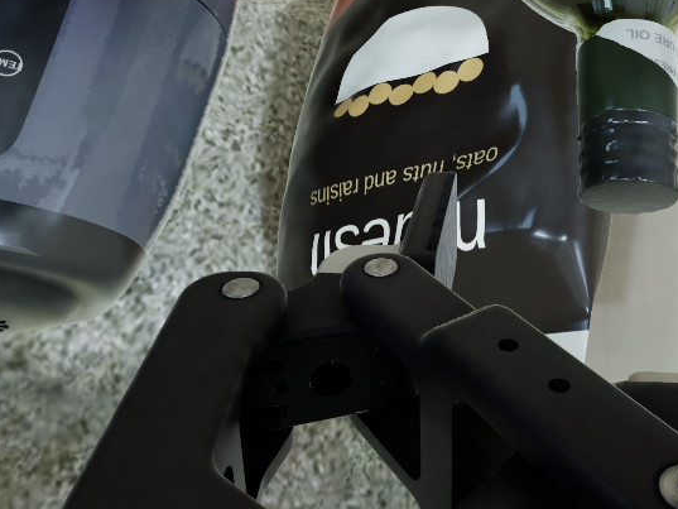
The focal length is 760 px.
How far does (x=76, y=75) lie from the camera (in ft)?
1.185

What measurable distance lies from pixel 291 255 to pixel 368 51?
0.145m

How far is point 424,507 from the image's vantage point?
10.9 centimetres

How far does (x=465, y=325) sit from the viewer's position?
0.094 m

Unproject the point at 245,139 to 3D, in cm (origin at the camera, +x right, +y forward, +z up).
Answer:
(-7.3, 67.1, 9.9)

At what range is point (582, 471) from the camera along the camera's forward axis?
7.3 centimetres

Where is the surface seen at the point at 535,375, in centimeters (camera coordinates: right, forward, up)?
(2.2, 8.5, -1.3)

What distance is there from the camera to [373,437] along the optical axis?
11.9 cm

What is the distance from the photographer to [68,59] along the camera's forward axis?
360 mm

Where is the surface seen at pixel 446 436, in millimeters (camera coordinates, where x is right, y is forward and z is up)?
(14, 97, -22)

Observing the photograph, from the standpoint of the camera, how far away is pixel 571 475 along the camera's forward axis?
75 mm

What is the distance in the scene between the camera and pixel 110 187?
374 mm

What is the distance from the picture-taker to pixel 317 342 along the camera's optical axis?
0.113m
